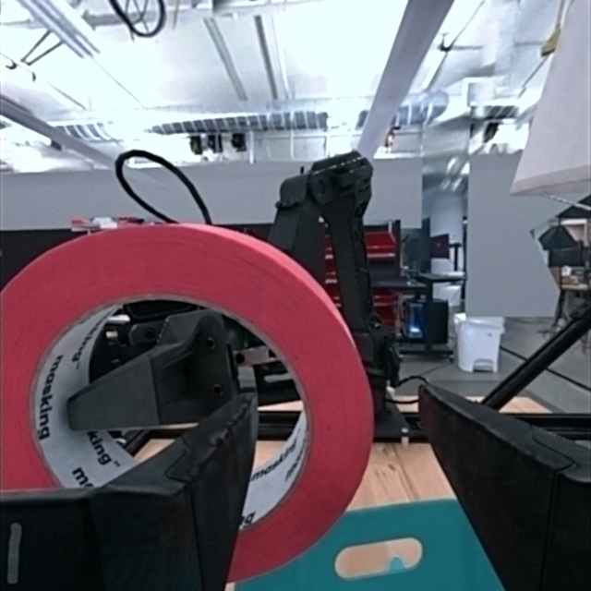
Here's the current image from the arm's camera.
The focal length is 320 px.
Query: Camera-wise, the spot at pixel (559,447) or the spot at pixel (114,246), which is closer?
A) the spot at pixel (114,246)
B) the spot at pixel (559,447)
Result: B
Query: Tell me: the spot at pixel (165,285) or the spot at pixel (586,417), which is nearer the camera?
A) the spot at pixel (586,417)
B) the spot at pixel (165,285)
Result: B
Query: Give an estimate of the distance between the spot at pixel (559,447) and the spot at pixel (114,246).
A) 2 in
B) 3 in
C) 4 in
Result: C
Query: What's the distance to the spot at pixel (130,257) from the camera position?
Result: 3 in
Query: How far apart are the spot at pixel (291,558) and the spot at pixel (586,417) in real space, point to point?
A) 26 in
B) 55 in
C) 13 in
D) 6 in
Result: A
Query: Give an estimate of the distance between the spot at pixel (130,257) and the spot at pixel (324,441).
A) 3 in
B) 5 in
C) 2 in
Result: A
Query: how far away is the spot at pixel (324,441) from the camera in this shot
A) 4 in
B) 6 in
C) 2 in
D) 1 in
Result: A
